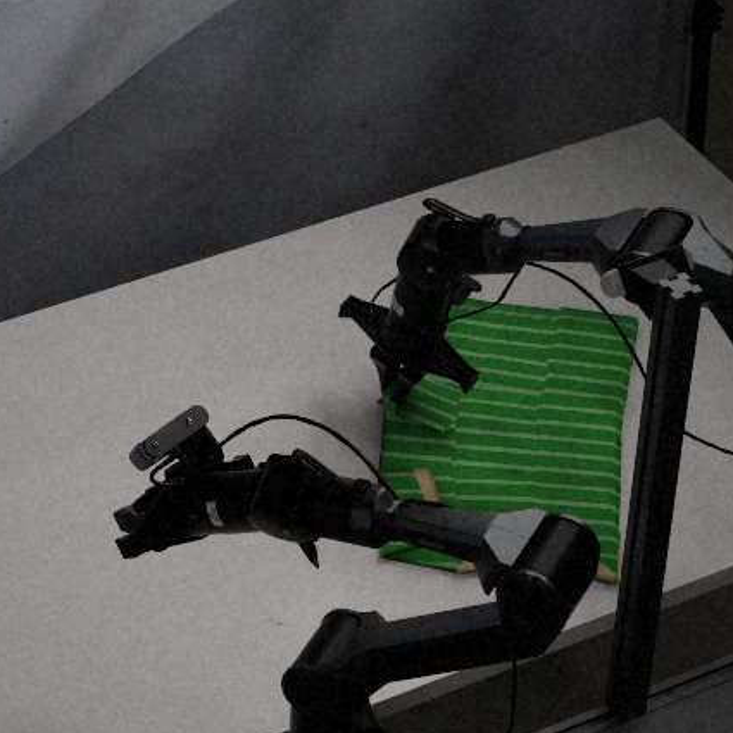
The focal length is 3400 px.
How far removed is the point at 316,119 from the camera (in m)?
4.219

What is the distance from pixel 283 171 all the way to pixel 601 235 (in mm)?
955

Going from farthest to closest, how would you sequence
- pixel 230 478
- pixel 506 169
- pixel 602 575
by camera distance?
pixel 506 169
pixel 602 575
pixel 230 478

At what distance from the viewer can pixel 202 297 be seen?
3791 millimetres

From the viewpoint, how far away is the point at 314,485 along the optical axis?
3.006 metres

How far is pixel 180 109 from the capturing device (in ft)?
13.416

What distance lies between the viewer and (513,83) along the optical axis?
14.263 feet

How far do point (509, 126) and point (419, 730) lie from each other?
783 millimetres

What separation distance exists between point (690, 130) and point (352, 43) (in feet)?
1.879

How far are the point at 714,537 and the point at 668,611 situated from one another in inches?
40.06

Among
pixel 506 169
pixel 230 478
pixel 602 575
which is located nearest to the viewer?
pixel 230 478

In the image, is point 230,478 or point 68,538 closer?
point 230,478

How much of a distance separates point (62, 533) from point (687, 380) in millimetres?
744

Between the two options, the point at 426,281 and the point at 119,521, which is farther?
the point at 426,281

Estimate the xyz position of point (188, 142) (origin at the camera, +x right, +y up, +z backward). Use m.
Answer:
(-0.215, 0.272, -4.121)

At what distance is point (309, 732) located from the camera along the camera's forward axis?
10.347 feet

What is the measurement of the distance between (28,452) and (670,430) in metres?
0.787

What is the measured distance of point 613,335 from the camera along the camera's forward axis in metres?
3.756

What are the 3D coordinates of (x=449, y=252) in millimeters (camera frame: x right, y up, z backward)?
(84, 115, -3436)

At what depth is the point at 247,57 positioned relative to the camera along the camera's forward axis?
13.465ft

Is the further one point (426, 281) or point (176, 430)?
point (426, 281)

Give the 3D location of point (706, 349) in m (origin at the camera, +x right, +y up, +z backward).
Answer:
(0.376, 0.019, -3.760)

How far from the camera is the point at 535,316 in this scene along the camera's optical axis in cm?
378.1
